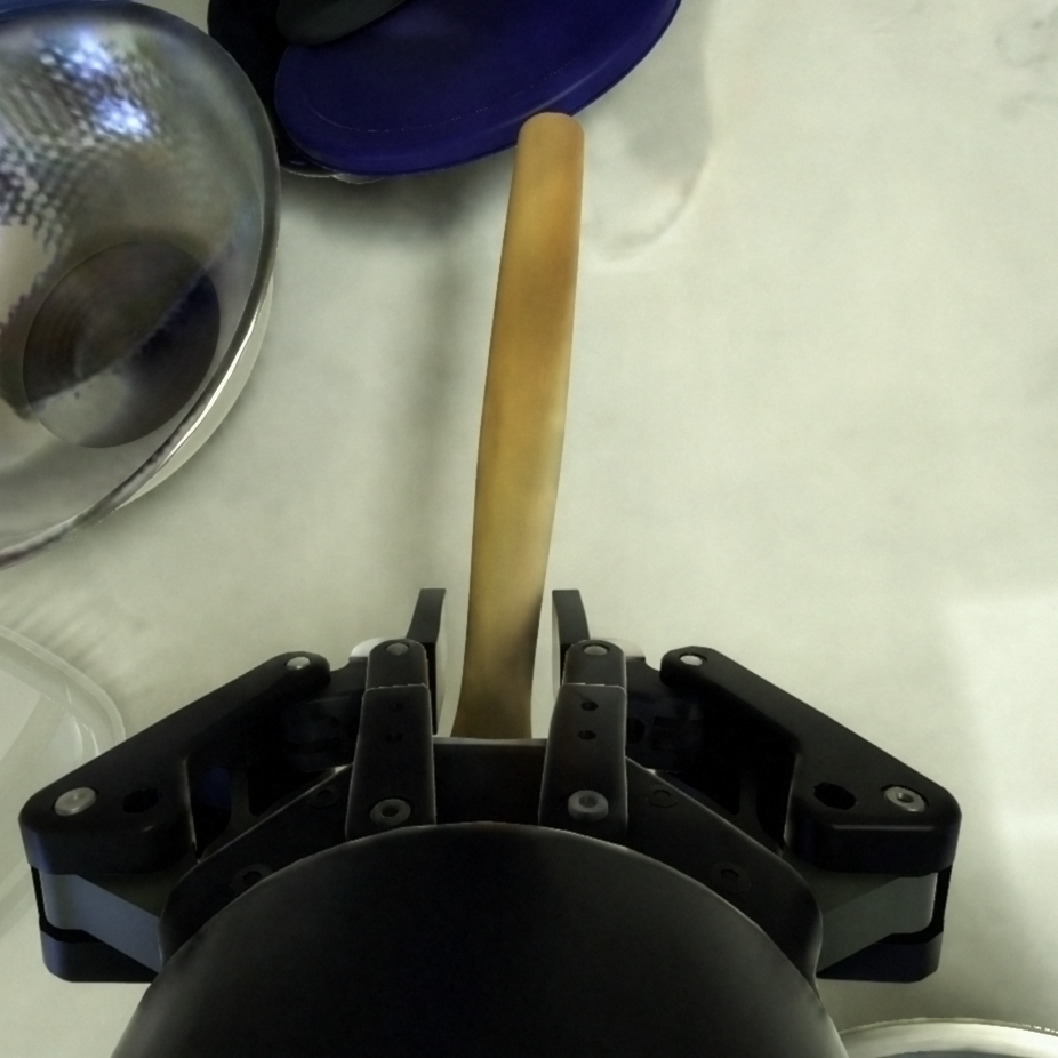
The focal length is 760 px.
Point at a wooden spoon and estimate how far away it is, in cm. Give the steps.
Position in the image: (553, 160)
Endpoints: (481, 422), (564, 430)
Apparent span = sqrt((564 - 481)^2 + (430 - 422)^2) = 83 px
Actual span ≈ 2.4 cm
Depth = focal length * actual span / apparent span = 760 * 2.4 / 83 = 22.0 cm
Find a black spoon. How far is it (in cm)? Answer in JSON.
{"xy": [330, 5], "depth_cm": 36.8}
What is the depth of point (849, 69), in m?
0.342
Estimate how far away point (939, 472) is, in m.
0.292
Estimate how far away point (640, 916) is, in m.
0.061
